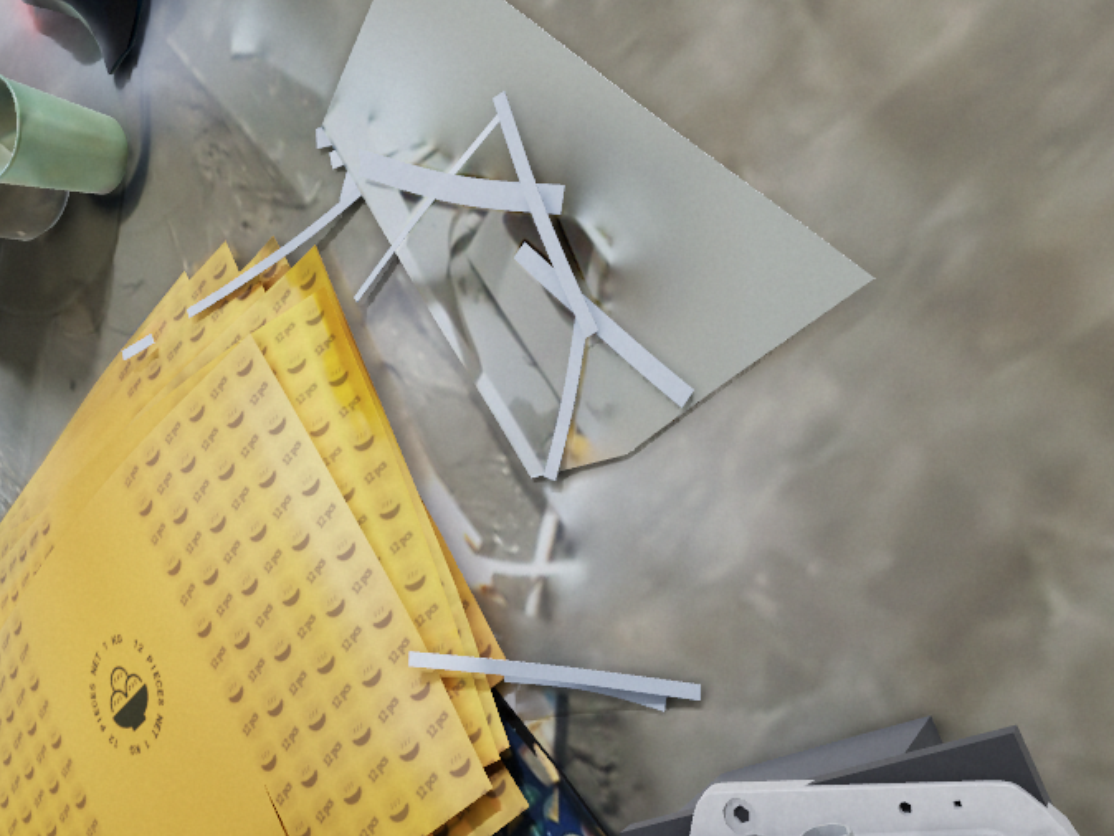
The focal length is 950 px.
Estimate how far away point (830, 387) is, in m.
0.562
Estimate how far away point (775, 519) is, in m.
0.579
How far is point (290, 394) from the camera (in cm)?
74.4
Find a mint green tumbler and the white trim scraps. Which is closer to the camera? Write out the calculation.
Mint green tumbler: pixel (32, 119), depth: about 80.6 cm
White trim scraps: pixel (490, 177), depth: about 67.4 cm
Compare the depths: 67.4 < 80.6
Closer to the camera: white trim scraps
